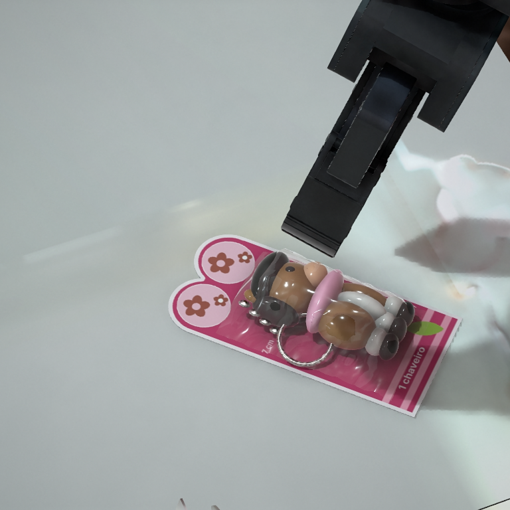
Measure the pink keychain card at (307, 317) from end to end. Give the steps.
Actual span ≈ 12.3 cm
Edge pixels: (198, 276), (438, 366)
Span in the image = √((438 - 198)² + (366 - 276)²) = 256 px
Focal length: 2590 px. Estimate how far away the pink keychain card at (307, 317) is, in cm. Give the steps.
Depth = focal length · actual span / span in the image = 2590 · 12.3 / 256 = 124.4 cm
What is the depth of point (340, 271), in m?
1.214
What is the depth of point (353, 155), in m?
1.039
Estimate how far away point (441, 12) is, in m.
1.004
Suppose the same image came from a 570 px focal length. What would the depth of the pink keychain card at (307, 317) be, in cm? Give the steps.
Depth = focal length · actual span / span in the image = 570 · 12.3 / 256 = 27.4 cm
